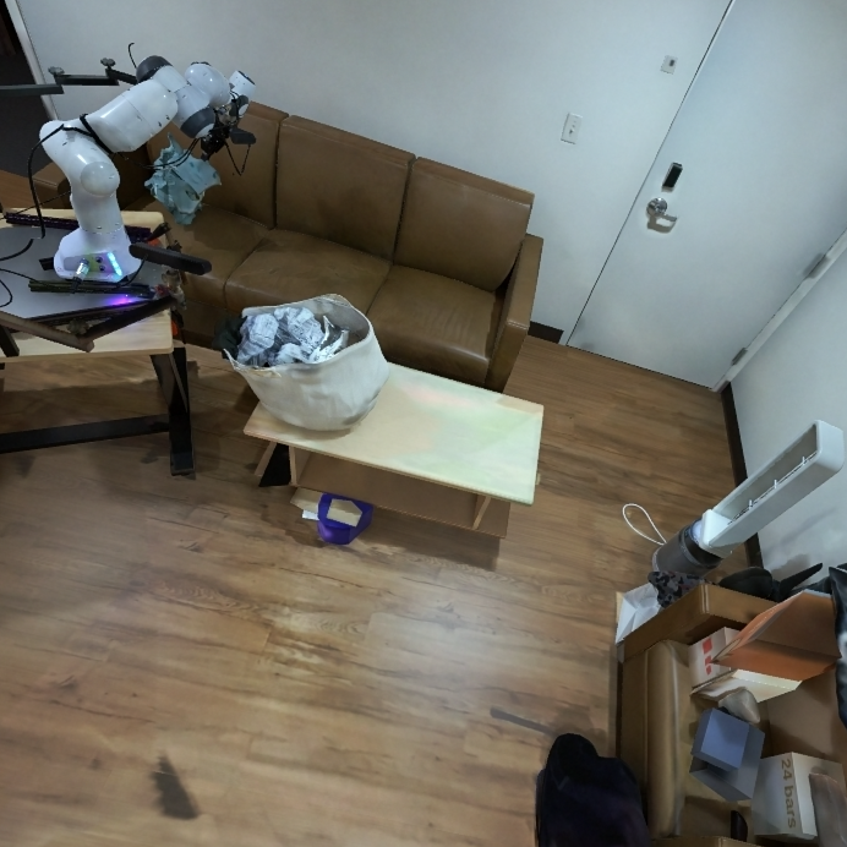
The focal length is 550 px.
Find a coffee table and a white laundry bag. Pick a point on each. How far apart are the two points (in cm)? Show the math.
Coffee table: pixel (474, 463), depth ~ 204.7 cm
White laundry bag: pixel (348, 375), depth ~ 176.4 cm
Offset across the image ~ 49.7 cm
Depth offset = 204.7 - 176.4 = 28.3 cm
Straight-line distance = sqrt(offset across the image**2 + depth offset**2) = sqrt(49.7**2 + 28.3**2) = 57.2 cm
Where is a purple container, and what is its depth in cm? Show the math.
Location: (347, 525)
Edges: (303, 512), (368, 526)
Apparent span = sqrt((368 - 303)**2 + (526 - 512)**2) = 66 px
Actual span ~ 26.8 cm
Depth = focal length * actual span / apparent span = 550 * 26.8 / 66 = 223.3 cm
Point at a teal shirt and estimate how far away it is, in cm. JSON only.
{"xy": [178, 192], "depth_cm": 216.9}
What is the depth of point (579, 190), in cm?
254.9
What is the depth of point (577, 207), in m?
2.61
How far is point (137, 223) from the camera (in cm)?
190.5
